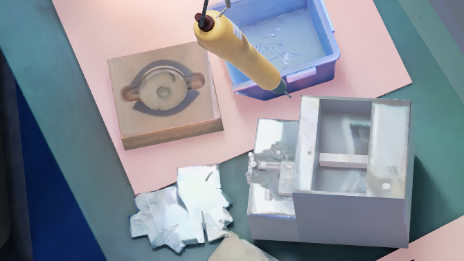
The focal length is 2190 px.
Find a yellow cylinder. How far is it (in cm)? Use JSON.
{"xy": [228, 39], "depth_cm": 237.1}
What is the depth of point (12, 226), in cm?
327.7
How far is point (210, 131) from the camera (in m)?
2.683
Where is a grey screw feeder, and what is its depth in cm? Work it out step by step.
Position in the image: (350, 153)
Edges: (325, 243), (334, 96)
Span in pixels = √((334 - 325)² + (243 - 96)²) = 147 px
Physical span ≈ 18.1 cm
Depth = focal length · physical span / span in pixels = 2190 · 18.1 / 147 = 269.7 cm
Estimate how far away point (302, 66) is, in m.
2.643
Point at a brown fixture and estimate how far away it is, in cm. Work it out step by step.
Position in the image: (177, 106)
Edges: (115, 105), (214, 84)
Span in pixels = √((214 - 115)² + (105 - 84)²) = 101 px
Physical span ≈ 12.5 cm
Depth = focal length · physical span / span in pixels = 2190 · 12.5 / 101 = 271.0 cm
